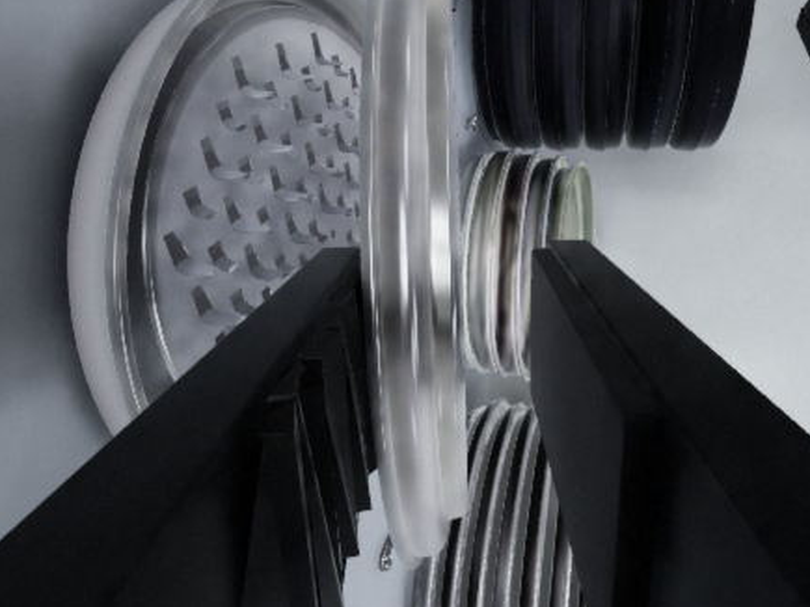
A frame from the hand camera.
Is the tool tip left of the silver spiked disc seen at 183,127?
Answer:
Nope.
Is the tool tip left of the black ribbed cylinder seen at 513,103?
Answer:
Yep.
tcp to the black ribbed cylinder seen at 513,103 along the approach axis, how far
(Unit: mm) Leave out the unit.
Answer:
224
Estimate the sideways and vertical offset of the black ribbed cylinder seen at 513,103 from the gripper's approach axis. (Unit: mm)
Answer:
34 right / 41 up
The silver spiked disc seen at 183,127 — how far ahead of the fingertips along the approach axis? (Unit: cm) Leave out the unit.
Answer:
1.7
